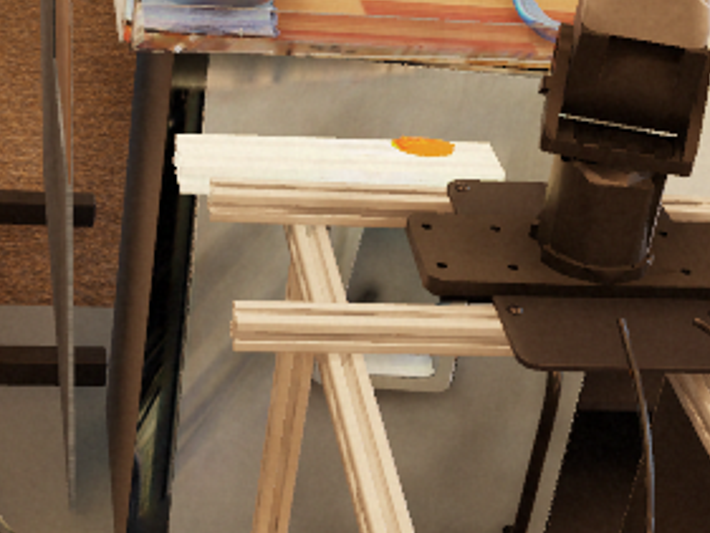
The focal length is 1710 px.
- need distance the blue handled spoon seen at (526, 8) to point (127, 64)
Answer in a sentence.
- Going straight from the blue handled spoon seen at (526, 8) to point (127, 64) covers 1.12 m.
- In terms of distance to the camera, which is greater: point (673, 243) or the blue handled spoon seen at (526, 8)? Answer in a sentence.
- Checking point (673, 243) against the blue handled spoon seen at (526, 8), the farther from the camera turns out to be the blue handled spoon seen at (526, 8).
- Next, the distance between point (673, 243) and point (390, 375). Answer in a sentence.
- The distance from point (673, 243) to point (390, 375) is 0.38 m.
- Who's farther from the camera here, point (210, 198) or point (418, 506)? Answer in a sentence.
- From the camera's viewpoint, the farther of point (210, 198) and point (418, 506) is point (418, 506).
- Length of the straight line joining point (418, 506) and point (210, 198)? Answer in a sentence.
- The straight-line distance between point (418, 506) and point (210, 198) is 0.49 m.
